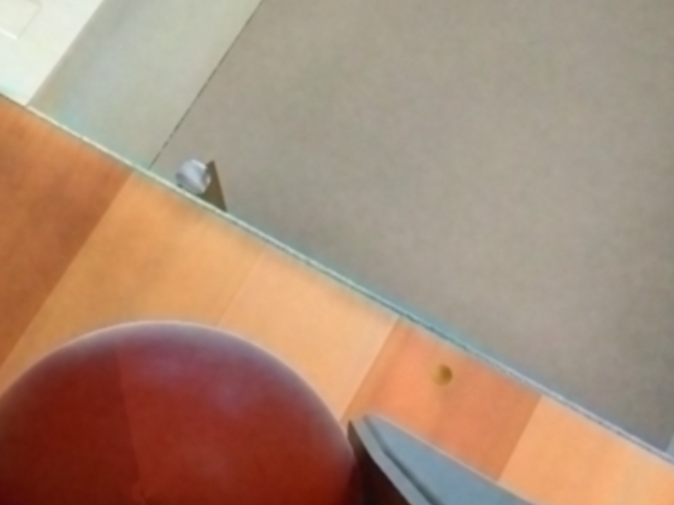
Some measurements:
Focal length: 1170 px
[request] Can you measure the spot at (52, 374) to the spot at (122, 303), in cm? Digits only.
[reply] 14.4
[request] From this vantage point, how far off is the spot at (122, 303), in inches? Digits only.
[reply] 8.7
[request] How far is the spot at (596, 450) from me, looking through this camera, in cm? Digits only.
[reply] 21.8
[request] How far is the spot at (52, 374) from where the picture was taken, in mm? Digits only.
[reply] 79
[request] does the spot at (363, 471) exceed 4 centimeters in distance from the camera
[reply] yes
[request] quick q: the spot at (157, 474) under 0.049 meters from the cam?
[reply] no
